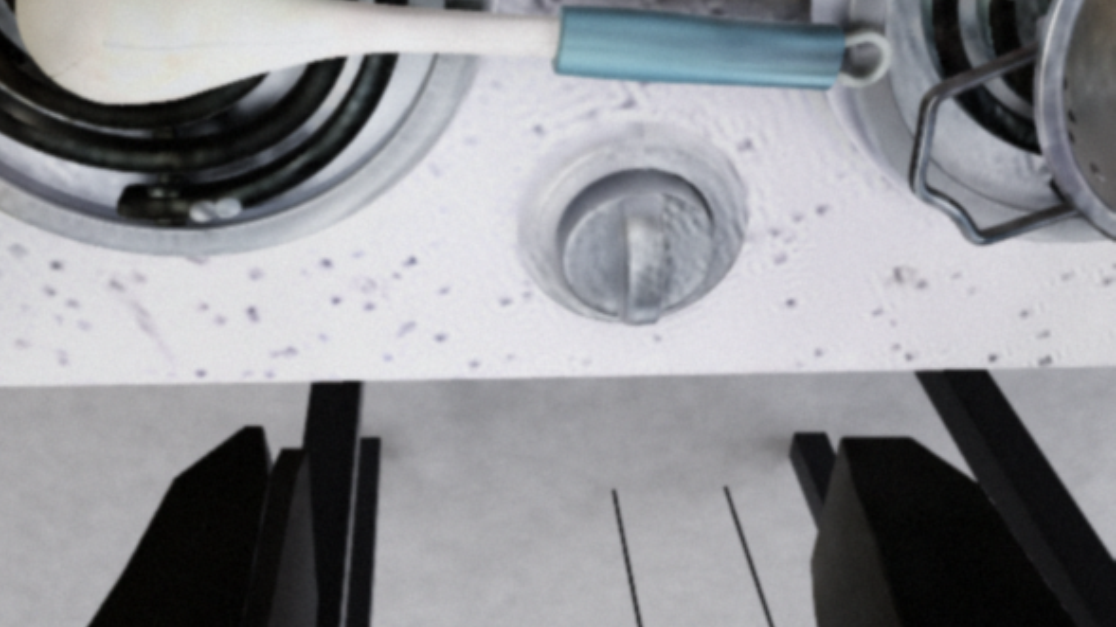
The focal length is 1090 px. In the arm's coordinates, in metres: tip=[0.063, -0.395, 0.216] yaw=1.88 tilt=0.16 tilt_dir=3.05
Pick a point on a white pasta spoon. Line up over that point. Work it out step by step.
White pasta spoon: pixel (133, 16)
Where the gripper would land: (501, 19)
Gap right in the picture ≈ -0.064 m
Gap up in the picture ≈ 0.018 m
Picture right, in the arm's axes = (cos(yaw), sin(yaw)) = (cos(1.88), sin(1.88)) = (-0.304, 0.953)
Picture up, in the arm's axes = (-sin(yaw), cos(yaw)) = (-0.953, -0.304)
Move = gap right * picture right + gap up * picture up = -0.064 * (-0.304, 0.953) + 0.018 * (-0.953, -0.304) = (0.002, -0.066) m
New position = tip + move = (0.063, -0.395) + (0.002, -0.066) = (0.065, -0.461) m
Length of the move = sqrt(0.002^2 + (-0.066)^2) = 0.066 m
Lined up before the move (within 0.02 m)? 0.066 >= 0.02, so no
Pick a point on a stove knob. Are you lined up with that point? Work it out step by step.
Stove knob: pixel (614, 228)
Where the gripper would land: (501, 19)
Gap right in the picture ≈ 0.025 m
Gap up in the picture ≈ -0.046 m
Picture right, in the arm's axes = (cos(yaw), sin(yaw)) = (cos(1.88), sin(1.88)) = (-0.304, 0.953)
Picture up, in the arm's axes = (-sin(yaw), cos(yaw)) = (-0.953, -0.304)
Move = gap right * picture right + gap up * picture up = 0.025 * (-0.304, 0.953) + (-0.046) * (-0.953, -0.304) = (0.036, 0.038) m
New position = tip + move = (0.063, -0.395) + (0.036, 0.038) = (0.099, -0.357) m
Length of the move = sqrt(0.036^2 + 0.038^2) = 0.052 m
Lined up (within 0.02 m)? 0.052 >= 0.02, so no
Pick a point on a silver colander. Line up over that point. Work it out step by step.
Silver colander: pixel (1077, 48)
Where the gripper would land: (501, 19)
Gap right in the picture ≈ 0.108 m
Gap up in the picture ≈ 0.004 m
Picture right, in the arm's axes = (cos(yaw), sin(yaw)) = (cos(1.88), sin(1.88)) = (-0.304, 0.953)
Picture up, in the arm's axes = (-sin(yaw), cos(yaw)) = (-0.953, -0.304)
Move = gap right * picture right + gap up * picture up = 0.108 * (-0.304, 0.953) + 0.004 * (-0.953, -0.304) = (-0.037, 0.102) m
New position = tip + move = (0.063, -0.395) + (-0.037, 0.102) = (0.026, -0.293) m
Length of the move = sqrt((-0.037)^2 + 0.102^2) = 0.109 m
Lined up before the move (within 0.02 m)? 0.109 >= 0.02, so no
